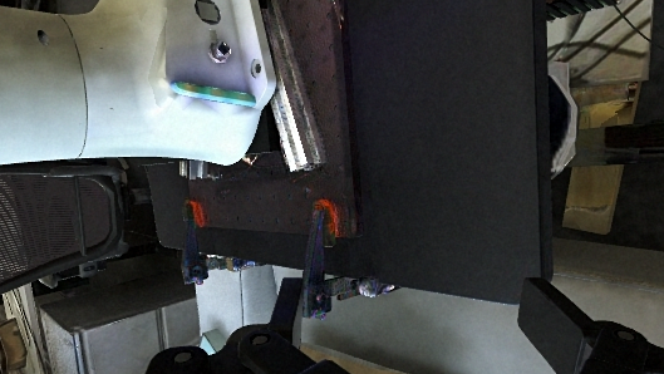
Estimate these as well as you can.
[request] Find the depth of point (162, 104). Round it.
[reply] 35 cm.
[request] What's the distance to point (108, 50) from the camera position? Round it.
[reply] 33 cm.
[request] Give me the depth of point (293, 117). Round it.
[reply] 38 cm.
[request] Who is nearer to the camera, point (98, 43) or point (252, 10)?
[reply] Point (98, 43).
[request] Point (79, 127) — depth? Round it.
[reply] 32 cm.
